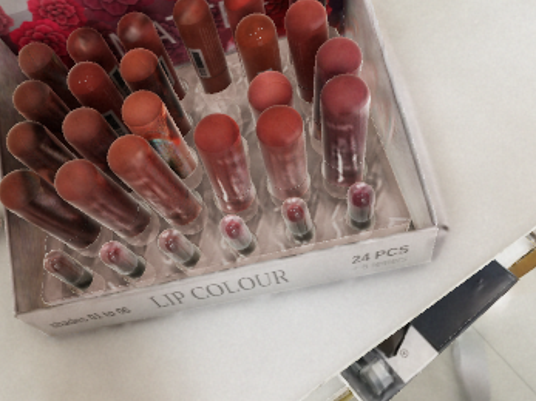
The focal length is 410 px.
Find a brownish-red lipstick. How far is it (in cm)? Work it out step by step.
Pixel: (102, 190)
Opposite edges: (90, 215), (114, 181)
Size in the image = sqrt((114 - 90)^2 + (215 - 181)^2) = 42 px
True size: about 2.1 cm
Distance from the camera = focal length * true size / size in the image = 410 * 2.1 / 42 = 20.5 cm
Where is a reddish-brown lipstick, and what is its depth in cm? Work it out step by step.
Pixel: (166, 201)
Opposite edges: (139, 195), (168, 166)
Size in the image = sqrt((168 - 139)^2 + (195 - 166)^2) = 41 px
True size: about 2.1 cm
Distance from the camera = focal length * true size / size in the image = 410 * 2.1 / 41 = 21.0 cm
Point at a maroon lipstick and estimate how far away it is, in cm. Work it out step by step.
Pixel: (349, 142)
Opposite edges: (321, 130), (367, 130)
Size in the image = 367 - 321 = 46 px
True size: about 2.1 cm
Distance from the camera = focal length * true size / size in the image = 410 * 2.1 / 46 = 18.7 cm
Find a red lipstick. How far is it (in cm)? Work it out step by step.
Pixel: (292, 173)
Opposite edges: (261, 154), (305, 150)
Size in the image = sqrt((305 - 261)^2 + (154 - 150)^2) = 44 px
True size: about 2.0 cm
Distance from the camera = focal length * true size / size in the image = 410 * 2.0 / 44 = 18.6 cm
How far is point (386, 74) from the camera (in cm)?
20.2
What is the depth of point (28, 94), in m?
0.217
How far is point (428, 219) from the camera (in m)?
0.192
